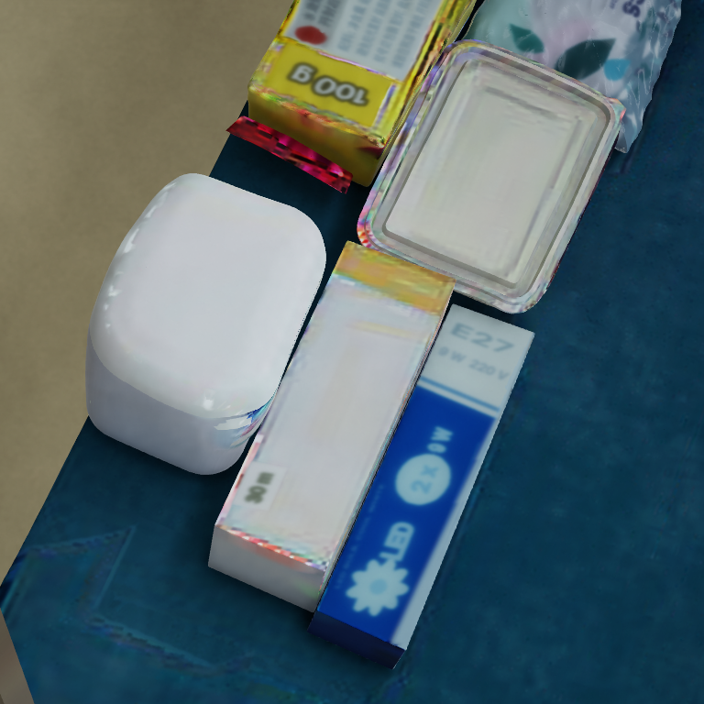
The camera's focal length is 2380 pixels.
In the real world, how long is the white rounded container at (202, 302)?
0.17 meters
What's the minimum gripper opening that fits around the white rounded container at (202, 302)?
0.12 meters
